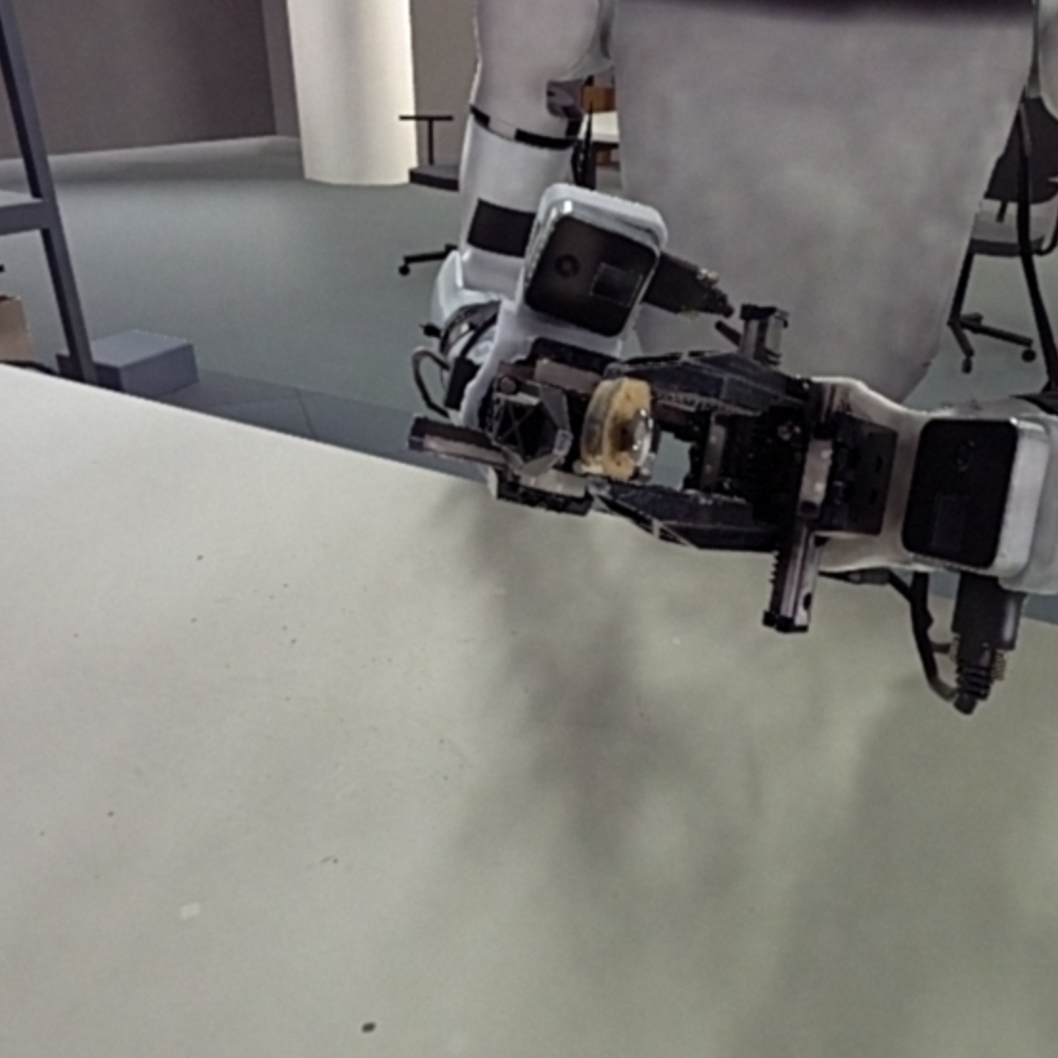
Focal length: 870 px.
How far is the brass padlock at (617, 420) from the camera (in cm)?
21.1
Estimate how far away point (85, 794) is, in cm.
31.0
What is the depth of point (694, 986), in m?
0.26
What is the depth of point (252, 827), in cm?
30.1
